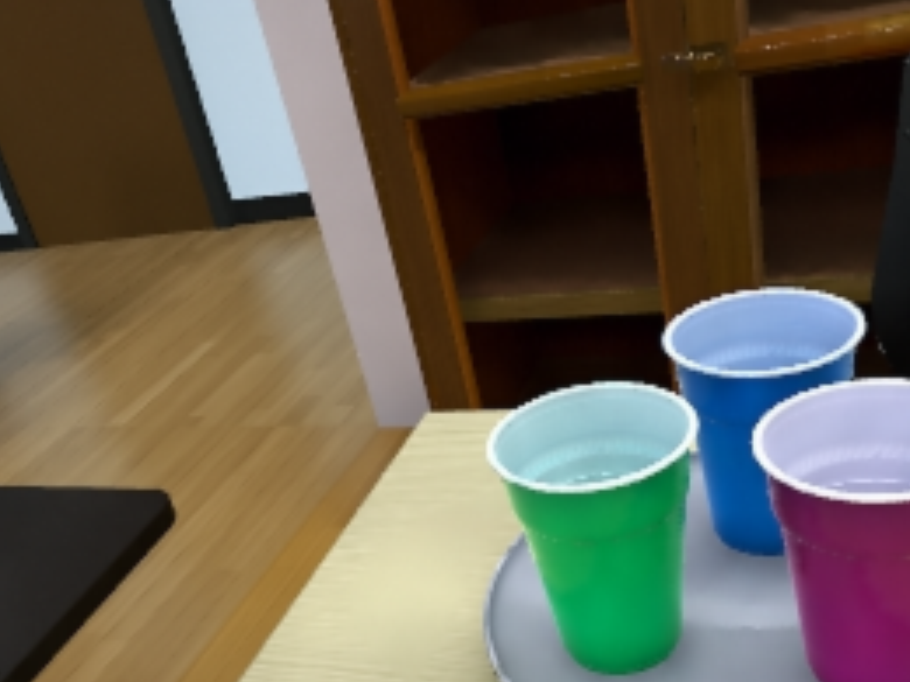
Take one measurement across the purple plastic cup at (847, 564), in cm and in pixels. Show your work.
Physical size ≈ 13.3 cm
Edge pixels: (817, 678), (898, 377)
Apparent size = √((898 − 817)² + (678 − 377)²) = 312 px
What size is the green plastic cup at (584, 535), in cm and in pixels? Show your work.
Physical size ≈ 13.2 cm
Edge pixels: (574, 660), (597, 384)
Apparent size = √((597 − 574)² + (660 − 384)²) = 277 px
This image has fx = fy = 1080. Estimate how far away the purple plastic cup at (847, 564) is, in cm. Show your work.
Depth = focal length × physical size / apparent size = 1080 × 13.3 / 312 = 46.0 cm
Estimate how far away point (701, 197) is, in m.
1.341
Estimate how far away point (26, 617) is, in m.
0.588
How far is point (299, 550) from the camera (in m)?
2.033
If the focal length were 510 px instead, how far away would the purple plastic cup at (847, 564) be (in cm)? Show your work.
Depth = focal length × physical size / apparent size = 510 × 13.3 / 312 = 21.7 cm
